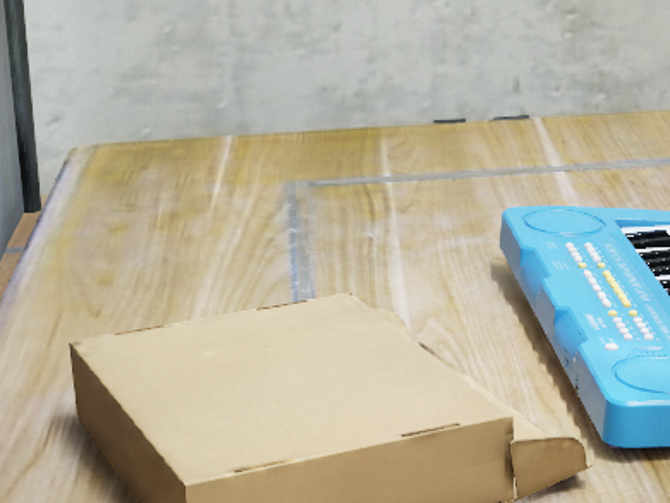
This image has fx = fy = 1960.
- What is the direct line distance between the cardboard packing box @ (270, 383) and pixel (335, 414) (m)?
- Approximately 0.07 meters.
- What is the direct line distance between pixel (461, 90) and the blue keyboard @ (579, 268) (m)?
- Approximately 0.71 meters.
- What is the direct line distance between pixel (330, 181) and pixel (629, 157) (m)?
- Approximately 0.31 meters.
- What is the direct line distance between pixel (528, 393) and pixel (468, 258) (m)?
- Approximately 0.33 meters.
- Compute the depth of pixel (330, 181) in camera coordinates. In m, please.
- Approximately 2.00 meters.
